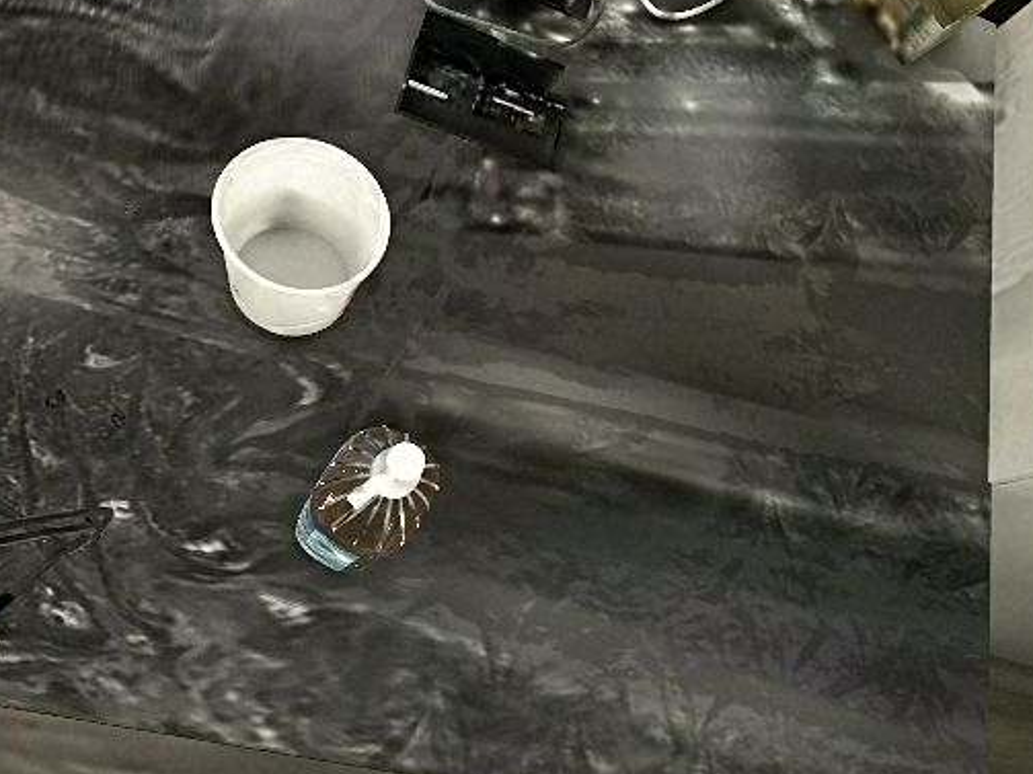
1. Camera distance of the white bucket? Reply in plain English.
Approximately 0.93m.
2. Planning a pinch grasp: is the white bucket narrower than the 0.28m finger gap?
Yes
